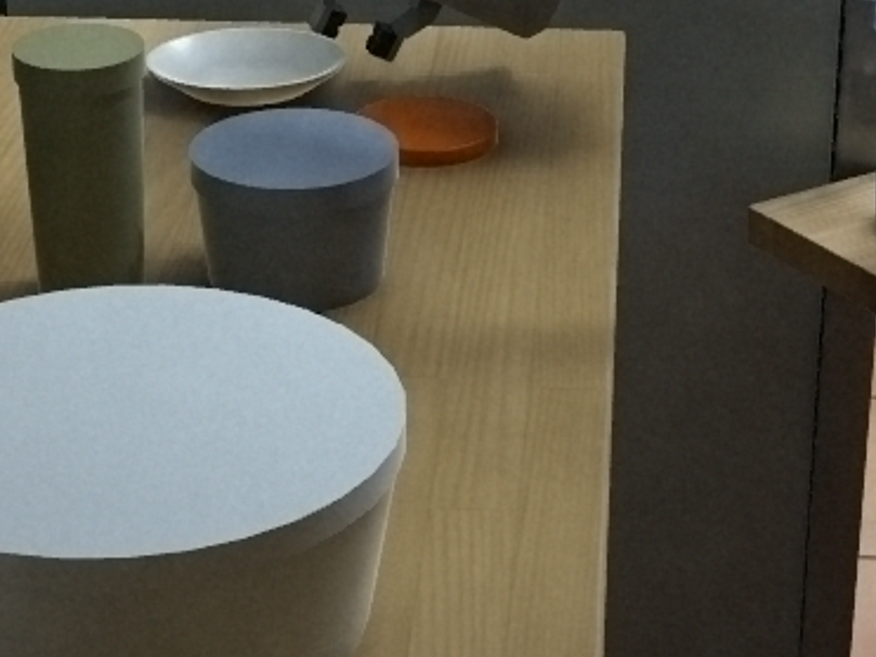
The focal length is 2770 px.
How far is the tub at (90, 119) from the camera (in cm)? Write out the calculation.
True size ≈ 5.7 cm
Edge pixels: (25, 159), (143, 159)
Size in pixels = 143 − 25 = 118 px
Distance from the camera = focal length × true size / size in pixels = 2770 × 5.7 / 118 = 133.8 cm
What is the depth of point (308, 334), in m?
1.135
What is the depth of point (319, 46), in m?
1.655
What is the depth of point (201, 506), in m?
1.008
